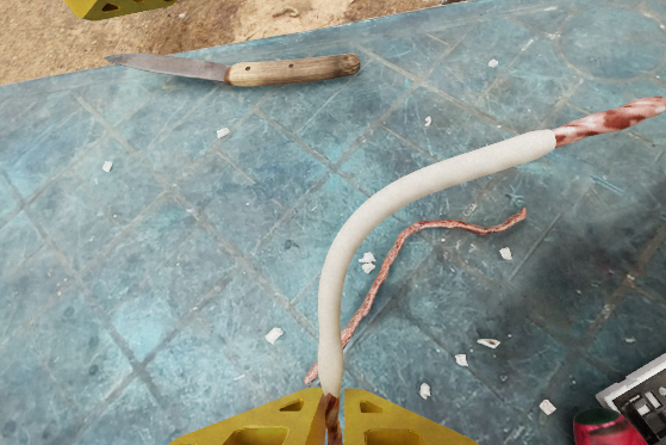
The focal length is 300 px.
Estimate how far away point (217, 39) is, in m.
1.43
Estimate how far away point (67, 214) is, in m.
0.24
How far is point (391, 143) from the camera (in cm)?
21.6
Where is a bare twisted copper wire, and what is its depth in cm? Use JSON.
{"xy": [358, 316], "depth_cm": 17.4}
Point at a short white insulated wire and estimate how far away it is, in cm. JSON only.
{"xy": [341, 254], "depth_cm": 6.4}
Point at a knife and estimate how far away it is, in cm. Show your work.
Pixel: (331, 65)
Opposite edges: (139, 69), (358, 69)
Size in the image = 358 - 139 = 219 px
True size ~ 17.6 cm
Distance from the camera = focal length * true size / size in the image = 300 * 17.6 / 219 = 24.1 cm
